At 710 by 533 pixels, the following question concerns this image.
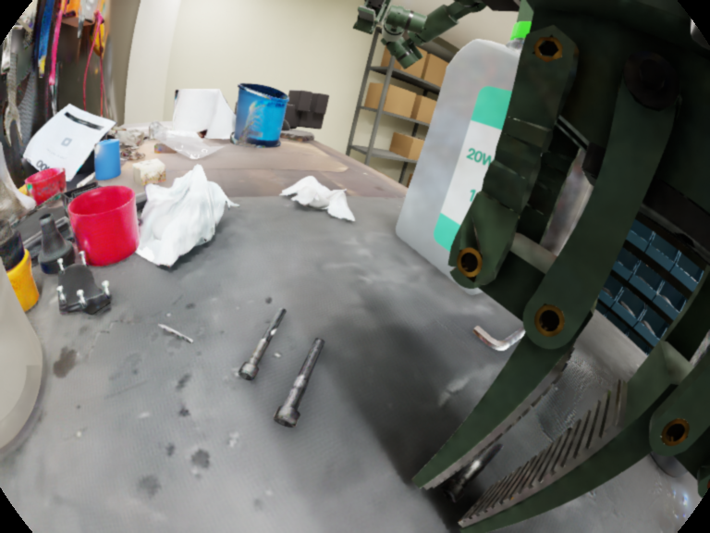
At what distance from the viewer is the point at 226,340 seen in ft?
0.412

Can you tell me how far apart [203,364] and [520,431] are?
0.153 meters

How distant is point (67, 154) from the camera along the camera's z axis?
21.9 centimetres

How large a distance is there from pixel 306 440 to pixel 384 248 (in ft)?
0.581

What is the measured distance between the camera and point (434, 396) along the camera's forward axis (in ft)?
0.406

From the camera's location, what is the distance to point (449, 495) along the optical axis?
8.1 centimetres

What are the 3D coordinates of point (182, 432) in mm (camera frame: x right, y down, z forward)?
(-64, 62, 82)

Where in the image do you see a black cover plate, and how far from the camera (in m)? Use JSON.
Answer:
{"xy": [77, 278], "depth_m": 0.119}

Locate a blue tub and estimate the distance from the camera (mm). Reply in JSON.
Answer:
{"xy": [257, 105], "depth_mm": 476}

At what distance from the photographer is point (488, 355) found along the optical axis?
0.507 ft

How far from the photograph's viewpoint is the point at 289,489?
3.00 inches

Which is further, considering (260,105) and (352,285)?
(260,105)

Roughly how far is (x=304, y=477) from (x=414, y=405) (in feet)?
0.193

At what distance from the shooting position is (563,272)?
0.040m

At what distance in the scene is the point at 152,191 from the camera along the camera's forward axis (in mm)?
168

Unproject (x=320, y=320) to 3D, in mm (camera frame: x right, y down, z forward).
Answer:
(-19, 29, 154)

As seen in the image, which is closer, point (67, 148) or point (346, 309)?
point (346, 309)

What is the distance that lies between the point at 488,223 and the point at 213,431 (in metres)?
0.111

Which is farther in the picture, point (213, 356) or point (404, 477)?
point (213, 356)

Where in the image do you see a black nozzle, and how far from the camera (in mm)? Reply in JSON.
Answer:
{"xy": [46, 260], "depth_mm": 111}

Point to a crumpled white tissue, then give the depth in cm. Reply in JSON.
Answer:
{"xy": [308, 196], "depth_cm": 27.7}
